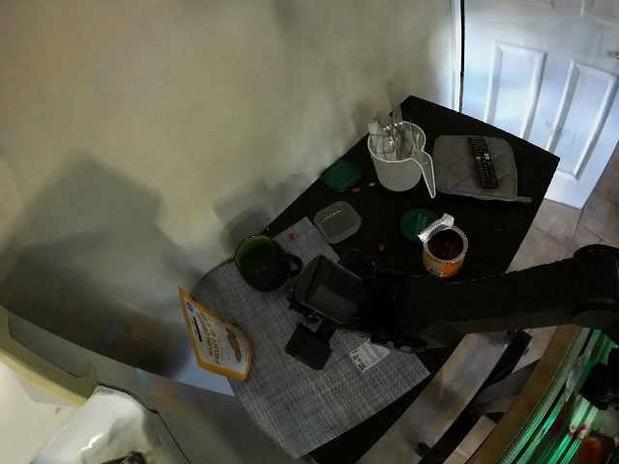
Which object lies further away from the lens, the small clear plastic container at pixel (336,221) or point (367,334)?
the small clear plastic container at pixel (336,221)
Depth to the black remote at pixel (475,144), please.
approximately 27.3in
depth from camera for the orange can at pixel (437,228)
approximately 22.5in
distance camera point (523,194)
approximately 24.5in
